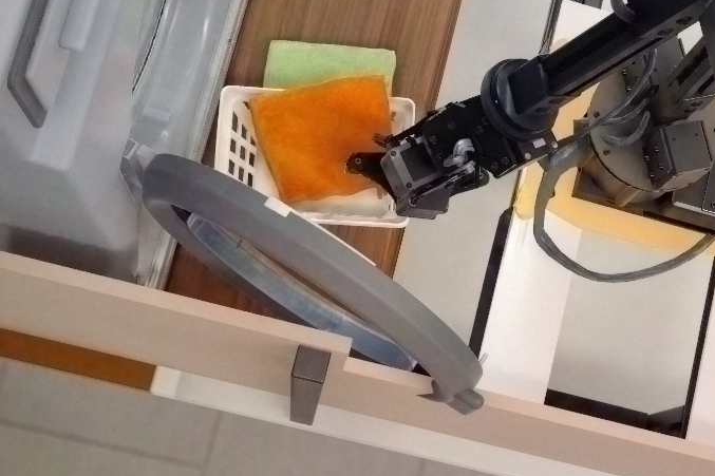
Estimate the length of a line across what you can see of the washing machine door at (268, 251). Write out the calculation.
Actual size ≈ 23.7 cm
Edge pixels: (141, 166), (474, 388)
Apparent size = √((474 - 141)² + (388 - 166)²) = 400 px
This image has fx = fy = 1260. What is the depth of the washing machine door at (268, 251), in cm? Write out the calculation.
Distance = focal length × actual size / apparent size = 1260 × 23.7 / 400 = 74.7 cm
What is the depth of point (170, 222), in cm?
81.8
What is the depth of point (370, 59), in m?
1.045
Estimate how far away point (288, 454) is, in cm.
183.5
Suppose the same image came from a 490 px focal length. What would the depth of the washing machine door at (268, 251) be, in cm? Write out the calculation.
Distance = focal length × actual size / apparent size = 490 × 23.7 / 400 = 29.0 cm
